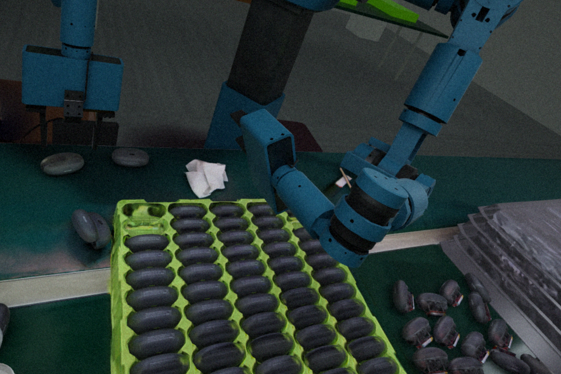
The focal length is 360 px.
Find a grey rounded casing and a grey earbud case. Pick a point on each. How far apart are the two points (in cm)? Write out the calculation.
Grey rounded casing: at (435, 299), depth ≈ 66.8 cm
Grey earbud case: at (57, 168), depth ≈ 63.6 cm
Offset in the image plane ≈ 72.1 cm
Depth offset = 66.8 - 63.6 = 3.2 cm
Total distance = √(offset in the image plane² + depth offset²) = √(72.1² + 3.2²) = 72.2 cm
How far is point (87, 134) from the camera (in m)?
1.044
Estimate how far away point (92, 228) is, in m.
0.537
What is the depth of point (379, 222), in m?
0.388
